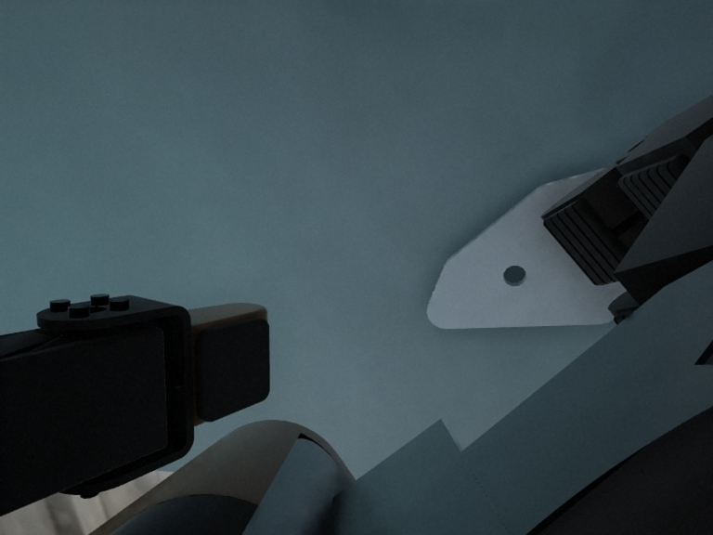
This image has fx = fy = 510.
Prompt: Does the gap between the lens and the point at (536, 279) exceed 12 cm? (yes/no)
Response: Yes

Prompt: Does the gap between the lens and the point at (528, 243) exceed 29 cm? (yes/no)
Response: No

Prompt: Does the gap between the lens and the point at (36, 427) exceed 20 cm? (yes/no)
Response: No

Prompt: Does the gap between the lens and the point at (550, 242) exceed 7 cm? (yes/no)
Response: Yes

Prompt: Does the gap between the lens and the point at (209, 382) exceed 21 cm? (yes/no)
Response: No

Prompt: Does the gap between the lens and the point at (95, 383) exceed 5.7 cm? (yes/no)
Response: Yes

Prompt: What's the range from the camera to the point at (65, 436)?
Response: Roughly 9.5 cm

